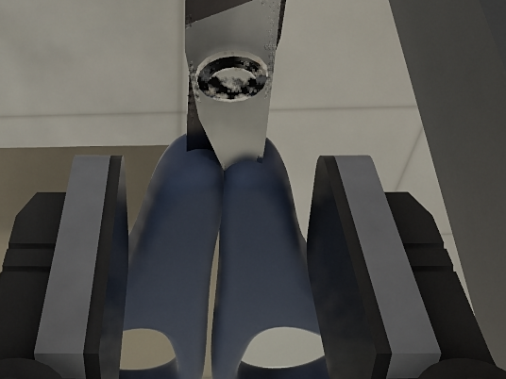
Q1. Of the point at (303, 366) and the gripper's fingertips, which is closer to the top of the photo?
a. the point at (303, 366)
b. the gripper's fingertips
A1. b. the gripper's fingertips

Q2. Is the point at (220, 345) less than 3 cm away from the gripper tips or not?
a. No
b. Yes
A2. a. No

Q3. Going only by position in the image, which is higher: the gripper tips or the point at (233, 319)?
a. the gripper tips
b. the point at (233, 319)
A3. a. the gripper tips

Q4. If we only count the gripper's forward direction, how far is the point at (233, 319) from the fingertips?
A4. 1.2 cm

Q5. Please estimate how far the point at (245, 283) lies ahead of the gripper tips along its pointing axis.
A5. 0.8 cm

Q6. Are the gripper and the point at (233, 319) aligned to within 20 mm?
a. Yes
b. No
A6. b. No

